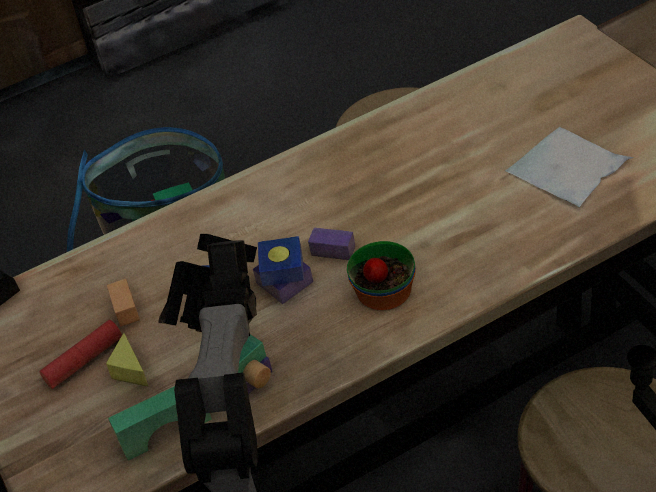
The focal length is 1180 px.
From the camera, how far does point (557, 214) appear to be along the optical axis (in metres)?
2.190

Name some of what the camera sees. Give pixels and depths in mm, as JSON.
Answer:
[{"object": "white paper sheet", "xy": [559, 154], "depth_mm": 2301}, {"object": "green arch block", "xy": [136, 436], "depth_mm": 1895}, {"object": "green bowl", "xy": [400, 250], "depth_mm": 2099}, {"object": "yellow triangular block", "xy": [128, 361], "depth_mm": 2019}, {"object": "red cylinder", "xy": [63, 363], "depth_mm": 2039}, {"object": "blue block", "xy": [291, 270], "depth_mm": 2082}]

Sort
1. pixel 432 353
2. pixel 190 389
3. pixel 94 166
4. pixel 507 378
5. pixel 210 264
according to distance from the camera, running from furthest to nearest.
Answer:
pixel 507 378
pixel 94 166
pixel 432 353
pixel 210 264
pixel 190 389

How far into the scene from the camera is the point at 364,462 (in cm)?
267.2

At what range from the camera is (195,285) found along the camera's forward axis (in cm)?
186.5

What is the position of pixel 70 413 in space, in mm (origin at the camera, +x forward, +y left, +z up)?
(2008, 437, -283)

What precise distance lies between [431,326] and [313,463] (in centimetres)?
113.6

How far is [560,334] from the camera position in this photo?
3.272 m

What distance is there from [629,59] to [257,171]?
32.26 inches

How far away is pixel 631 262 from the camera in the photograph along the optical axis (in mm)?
2223

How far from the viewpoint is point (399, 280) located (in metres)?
2.074

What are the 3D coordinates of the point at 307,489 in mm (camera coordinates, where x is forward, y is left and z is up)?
(2629, 45, -542)

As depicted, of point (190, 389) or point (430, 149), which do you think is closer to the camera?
point (190, 389)

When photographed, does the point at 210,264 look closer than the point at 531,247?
Yes

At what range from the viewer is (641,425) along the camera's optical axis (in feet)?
7.231

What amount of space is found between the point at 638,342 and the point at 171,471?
5.656ft

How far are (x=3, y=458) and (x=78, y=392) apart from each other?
0.166 meters

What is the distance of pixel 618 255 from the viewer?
86.06 inches
